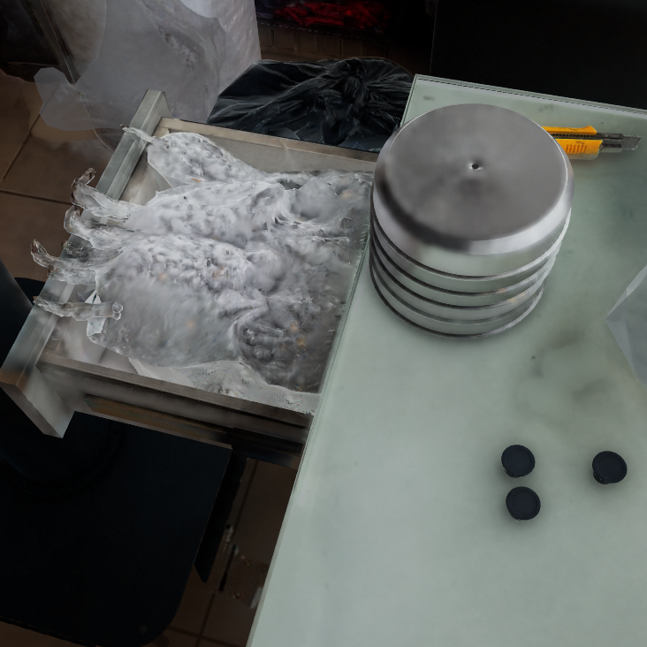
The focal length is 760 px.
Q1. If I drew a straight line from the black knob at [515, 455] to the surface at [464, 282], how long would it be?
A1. 135 millimeters

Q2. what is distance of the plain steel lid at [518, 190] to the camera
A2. 560 millimeters

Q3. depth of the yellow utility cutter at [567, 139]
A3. 728 millimeters

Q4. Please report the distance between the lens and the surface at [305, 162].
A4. 866 millimeters

